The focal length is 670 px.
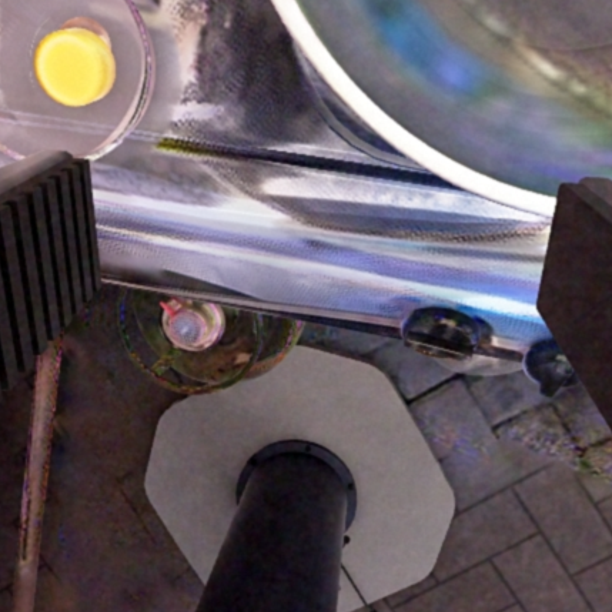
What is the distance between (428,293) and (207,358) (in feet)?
2.052

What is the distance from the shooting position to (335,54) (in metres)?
0.214

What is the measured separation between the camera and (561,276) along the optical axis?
0.305 feet

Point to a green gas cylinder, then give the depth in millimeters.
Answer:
(204, 348), 846 millimeters

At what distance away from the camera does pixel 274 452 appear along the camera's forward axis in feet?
3.768

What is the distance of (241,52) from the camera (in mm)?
308

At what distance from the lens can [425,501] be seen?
1.151 meters

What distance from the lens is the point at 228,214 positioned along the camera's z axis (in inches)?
13.29

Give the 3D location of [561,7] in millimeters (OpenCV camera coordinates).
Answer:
(101, -118, 265)

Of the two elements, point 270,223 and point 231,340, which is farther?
point 231,340

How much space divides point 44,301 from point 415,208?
0.832 feet

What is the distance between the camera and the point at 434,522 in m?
1.158

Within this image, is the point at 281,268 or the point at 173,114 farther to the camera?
the point at 281,268

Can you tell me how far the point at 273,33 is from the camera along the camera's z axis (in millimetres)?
305

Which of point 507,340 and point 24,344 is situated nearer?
point 24,344

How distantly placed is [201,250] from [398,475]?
0.877 meters

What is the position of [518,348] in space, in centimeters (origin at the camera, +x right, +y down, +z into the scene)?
(12.2, 2.5, 38.3)

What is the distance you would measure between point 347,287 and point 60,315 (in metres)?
0.275
